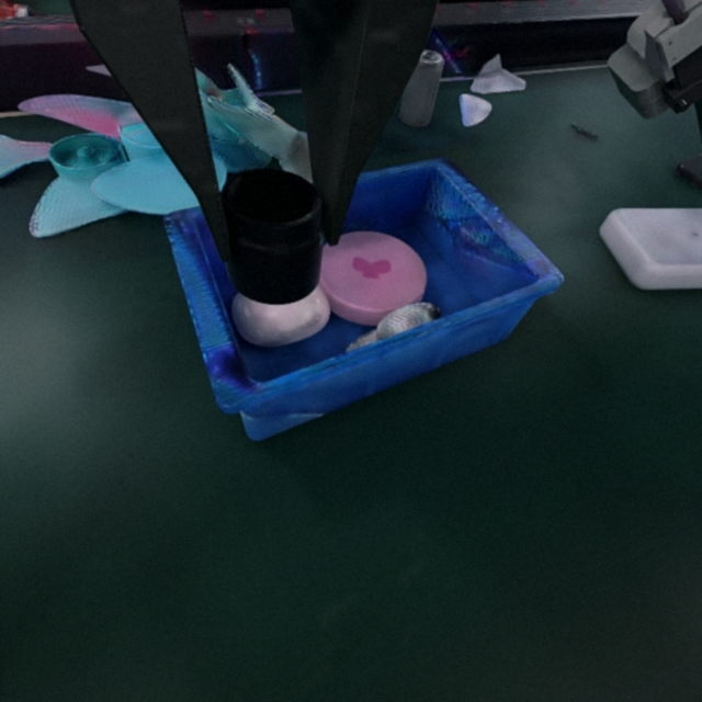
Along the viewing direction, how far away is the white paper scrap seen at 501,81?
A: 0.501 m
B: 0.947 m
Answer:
A
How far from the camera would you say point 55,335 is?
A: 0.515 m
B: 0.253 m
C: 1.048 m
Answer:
B
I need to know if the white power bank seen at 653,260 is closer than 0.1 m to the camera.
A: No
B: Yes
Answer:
A
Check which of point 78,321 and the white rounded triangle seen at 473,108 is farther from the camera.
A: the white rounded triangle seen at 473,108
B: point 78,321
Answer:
A
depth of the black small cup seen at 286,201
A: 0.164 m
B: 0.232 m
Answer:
A
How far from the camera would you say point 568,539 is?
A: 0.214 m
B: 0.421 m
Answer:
A
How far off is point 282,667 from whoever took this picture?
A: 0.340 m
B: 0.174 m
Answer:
B
